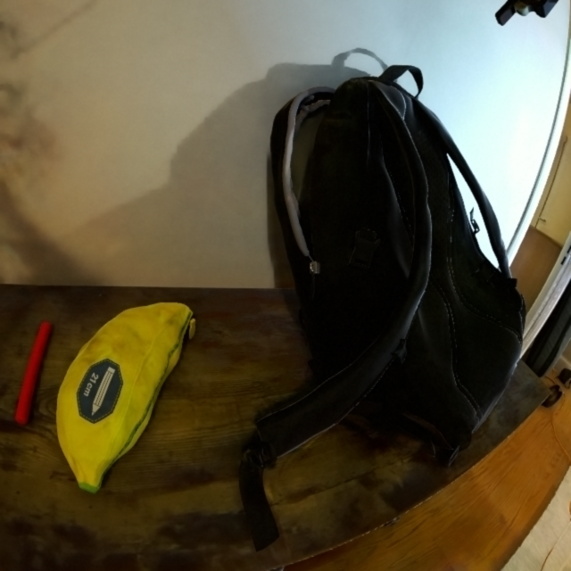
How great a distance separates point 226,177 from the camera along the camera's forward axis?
35.8 cm

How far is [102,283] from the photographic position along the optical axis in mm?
370

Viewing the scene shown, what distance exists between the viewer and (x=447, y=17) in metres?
0.293

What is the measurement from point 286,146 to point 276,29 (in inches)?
6.76

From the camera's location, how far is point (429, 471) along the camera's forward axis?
0.228 metres

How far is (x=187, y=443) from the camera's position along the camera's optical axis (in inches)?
8.28

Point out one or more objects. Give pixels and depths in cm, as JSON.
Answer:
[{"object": "black backpack", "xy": [344, 150], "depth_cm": 28.1}, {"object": "red marker", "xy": [28, 392], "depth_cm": 17.8}]

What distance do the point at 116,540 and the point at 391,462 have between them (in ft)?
0.798

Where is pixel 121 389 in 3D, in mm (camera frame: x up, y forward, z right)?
(-79, 190, -124)

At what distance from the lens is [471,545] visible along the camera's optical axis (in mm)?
654

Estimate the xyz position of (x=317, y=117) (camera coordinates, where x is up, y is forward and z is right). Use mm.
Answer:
(211, 328, 40)

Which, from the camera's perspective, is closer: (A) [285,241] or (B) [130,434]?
(B) [130,434]

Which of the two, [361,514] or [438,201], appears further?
[438,201]

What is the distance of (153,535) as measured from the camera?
5.35 inches

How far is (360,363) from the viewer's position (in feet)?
0.765

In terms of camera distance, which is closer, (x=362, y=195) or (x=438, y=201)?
(x=362, y=195)

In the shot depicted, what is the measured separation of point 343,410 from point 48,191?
1.372 feet

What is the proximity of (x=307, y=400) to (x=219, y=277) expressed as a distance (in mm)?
267
